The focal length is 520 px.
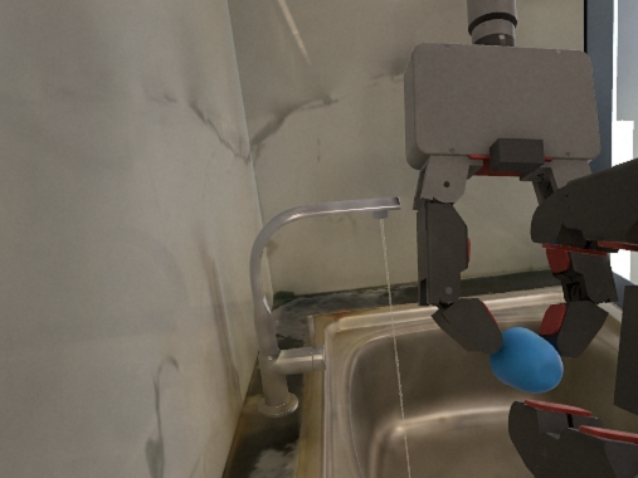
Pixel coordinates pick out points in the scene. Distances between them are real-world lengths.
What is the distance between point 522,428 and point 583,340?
16.7cm

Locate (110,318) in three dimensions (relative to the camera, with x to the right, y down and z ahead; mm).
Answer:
(-125, 48, 317)

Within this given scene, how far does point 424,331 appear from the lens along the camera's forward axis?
80.9 centimetres

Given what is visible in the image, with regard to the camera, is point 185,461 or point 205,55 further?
point 205,55

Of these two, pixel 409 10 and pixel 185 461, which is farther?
pixel 409 10

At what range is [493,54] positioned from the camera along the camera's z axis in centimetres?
48.3

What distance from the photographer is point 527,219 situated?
911mm

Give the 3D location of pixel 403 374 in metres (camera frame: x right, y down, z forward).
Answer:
(0.135, 0.216, 0.820)

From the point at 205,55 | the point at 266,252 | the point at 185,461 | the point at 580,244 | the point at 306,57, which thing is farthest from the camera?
the point at 266,252

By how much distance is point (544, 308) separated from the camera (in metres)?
0.81

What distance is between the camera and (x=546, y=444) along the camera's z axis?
26.8cm

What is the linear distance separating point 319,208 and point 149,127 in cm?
19.5

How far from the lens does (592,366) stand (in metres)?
0.71

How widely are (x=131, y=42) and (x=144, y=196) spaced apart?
121 millimetres

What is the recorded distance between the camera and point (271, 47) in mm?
852

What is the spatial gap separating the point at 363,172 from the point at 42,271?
2.263 feet

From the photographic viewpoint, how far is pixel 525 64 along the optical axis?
48.3 cm

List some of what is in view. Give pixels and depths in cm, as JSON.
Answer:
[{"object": "metallic tap", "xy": [269, 408], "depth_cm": 59.6}]
